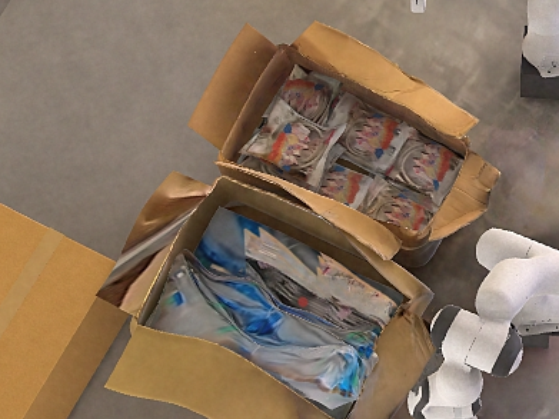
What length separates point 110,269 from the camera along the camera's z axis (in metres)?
3.950

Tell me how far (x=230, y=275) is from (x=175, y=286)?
0.211 meters

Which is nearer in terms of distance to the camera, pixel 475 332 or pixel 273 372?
pixel 475 332

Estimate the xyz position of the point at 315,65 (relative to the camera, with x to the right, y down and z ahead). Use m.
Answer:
(0.104, -0.420, 4.215)

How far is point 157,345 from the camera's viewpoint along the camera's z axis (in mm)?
3803

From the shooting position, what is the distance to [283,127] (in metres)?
4.130

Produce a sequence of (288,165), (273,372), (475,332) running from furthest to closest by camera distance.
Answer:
(288,165) > (273,372) > (475,332)

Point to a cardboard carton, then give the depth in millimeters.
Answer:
(23, 349), 3906 millimeters

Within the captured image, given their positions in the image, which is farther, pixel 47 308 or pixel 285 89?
pixel 285 89

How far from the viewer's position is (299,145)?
4106 mm

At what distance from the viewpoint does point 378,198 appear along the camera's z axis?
160.57 inches

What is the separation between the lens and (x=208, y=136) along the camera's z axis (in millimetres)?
3986

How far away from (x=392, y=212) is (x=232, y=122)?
511 mm

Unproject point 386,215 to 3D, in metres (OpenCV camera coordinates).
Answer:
(0.300, 0.016, 4.038)

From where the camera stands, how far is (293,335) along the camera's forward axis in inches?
151.75

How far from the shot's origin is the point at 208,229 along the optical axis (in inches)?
163.76

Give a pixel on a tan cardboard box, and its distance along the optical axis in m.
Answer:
(230, 405), 3.710 m

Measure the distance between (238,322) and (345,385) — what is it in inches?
15.92

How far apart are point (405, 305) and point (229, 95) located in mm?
758
